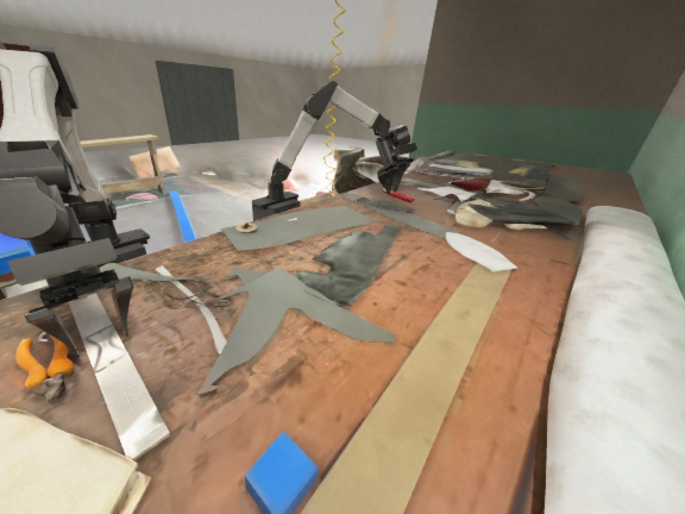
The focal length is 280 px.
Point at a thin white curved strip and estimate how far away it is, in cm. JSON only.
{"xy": [218, 342], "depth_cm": 47.5}
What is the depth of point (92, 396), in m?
0.385
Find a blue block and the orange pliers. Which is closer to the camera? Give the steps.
Blue block: at (284, 490), depth ≈ 27.6 cm
Orange pliers: at (46, 389), depth ≈ 37.3 cm
Comparison: 27.6 < 37.3
Answer: blue block
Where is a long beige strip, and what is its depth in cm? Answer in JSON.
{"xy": [365, 487], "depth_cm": 29.2}
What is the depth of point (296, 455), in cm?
30.4
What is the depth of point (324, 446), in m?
0.339
